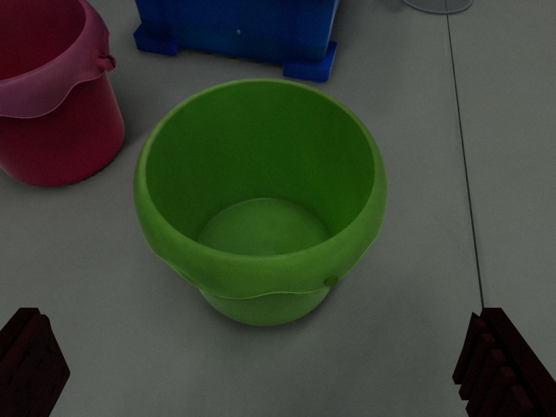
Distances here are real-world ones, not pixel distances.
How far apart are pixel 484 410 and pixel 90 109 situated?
0.266 m

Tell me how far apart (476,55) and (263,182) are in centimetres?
26.8

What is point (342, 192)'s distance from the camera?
0.228m

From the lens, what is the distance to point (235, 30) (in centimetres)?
34.7

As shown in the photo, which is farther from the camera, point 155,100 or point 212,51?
point 212,51

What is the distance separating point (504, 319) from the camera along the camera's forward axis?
0.083 m

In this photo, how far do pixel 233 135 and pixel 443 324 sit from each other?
6.61 inches

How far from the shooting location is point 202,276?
0.156m

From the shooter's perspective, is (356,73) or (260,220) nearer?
(260,220)

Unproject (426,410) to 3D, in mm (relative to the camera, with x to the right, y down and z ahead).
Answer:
(79, 107, 210)

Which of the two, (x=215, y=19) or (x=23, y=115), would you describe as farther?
(x=215, y=19)

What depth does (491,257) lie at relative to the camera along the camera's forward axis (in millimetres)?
261

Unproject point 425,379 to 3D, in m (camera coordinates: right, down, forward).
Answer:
(0.082, 0.094, 0.218)

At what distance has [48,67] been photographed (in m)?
0.217

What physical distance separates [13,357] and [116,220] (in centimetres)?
20.9

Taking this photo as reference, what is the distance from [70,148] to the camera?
26.5 centimetres

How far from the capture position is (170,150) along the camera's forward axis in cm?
20.1
